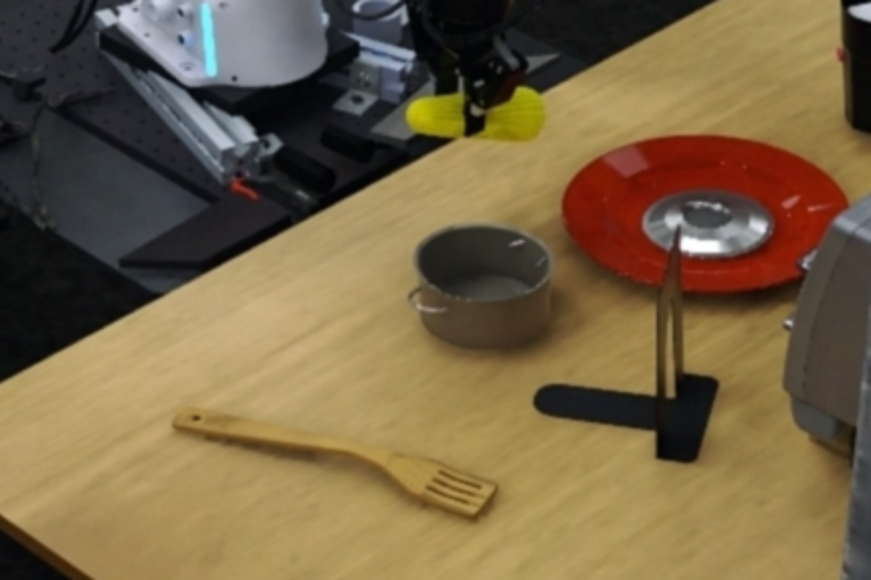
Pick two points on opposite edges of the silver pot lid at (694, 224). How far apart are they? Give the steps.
Real size ≈ 11.6 cm
Edge pixels: (643, 224), (773, 224)
Size in pixels = 773 − 643 = 130 px
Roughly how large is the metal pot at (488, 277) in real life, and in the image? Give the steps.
Real size ≈ 11.2 cm
Edge pixels: (418, 280), (549, 292)
Size in pixels = √((549 − 418)² + (292 − 280)²) = 132 px
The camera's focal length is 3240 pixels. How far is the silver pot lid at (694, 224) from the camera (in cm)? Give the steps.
Distance = focal length × real size ÷ size in pixels = 3240 × 11.6 ÷ 130 = 289.1 cm
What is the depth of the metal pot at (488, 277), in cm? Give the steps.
Distance = focal length × real size ÷ size in pixels = 3240 × 11.2 ÷ 132 = 274.9 cm
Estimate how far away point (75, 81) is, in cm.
327.2
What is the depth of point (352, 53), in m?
3.234
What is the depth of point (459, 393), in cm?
269.0
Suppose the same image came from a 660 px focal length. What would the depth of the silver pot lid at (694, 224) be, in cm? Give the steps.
Distance = focal length × real size ÷ size in pixels = 660 × 11.6 ÷ 130 = 58.9 cm
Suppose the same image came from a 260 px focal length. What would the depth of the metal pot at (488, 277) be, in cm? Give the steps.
Distance = focal length × real size ÷ size in pixels = 260 × 11.2 ÷ 132 = 22.1 cm
